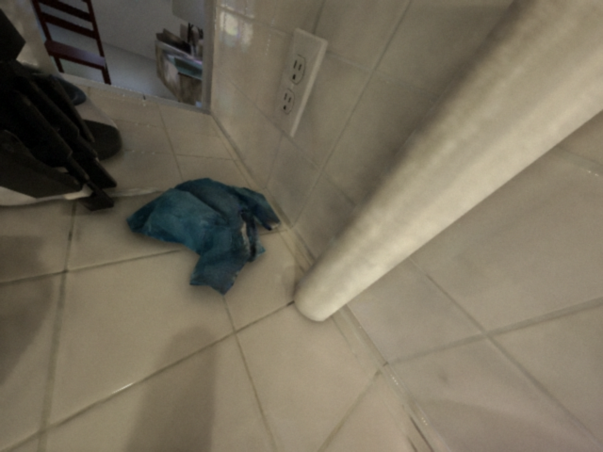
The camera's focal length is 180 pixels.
(1) is the surface at (479, 151) further away than 60mm from cam
a. Yes
b. No
Solution: a.
(2) depth from camera for the tall white paper roll seen at (522, 56)
a. 67mm
b. 32mm
Solution: a.
(3) Tell me the distance from the viewpoint to the blue cloth seen at (180, 209).
a. 377mm
b. 198mm
Solution: b.
(4) Between the surface at (39, 250) and the surface at (41, 316), what's closest to the camera?
a. the surface at (39, 250)
b. the surface at (41, 316)
Solution: b.
(5) What's the distance between the blue cloth seen at (180, 209) and the surface at (41, 316)?
a. 124mm
b. 555mm
c. 1172mm
d. 263mm
Solution: a.
(6) What's nearer the camera in this picture, the surface at (548, 329) or the surface at (564, 93)?
a. the surface at (548, 329)
b. the surface at (564, 93)
Solution: b.
(7) camera to the surface at (58, 366) distance pls
a. 253mm
b. 120mm
Solution: b.
(8) How far are the tall white paper roll seen at (522, 56) and the surface at (479, 151) from each other?
a. 18mm
b. 10mm
c. 33mm
d. 5mm
Solution: c.
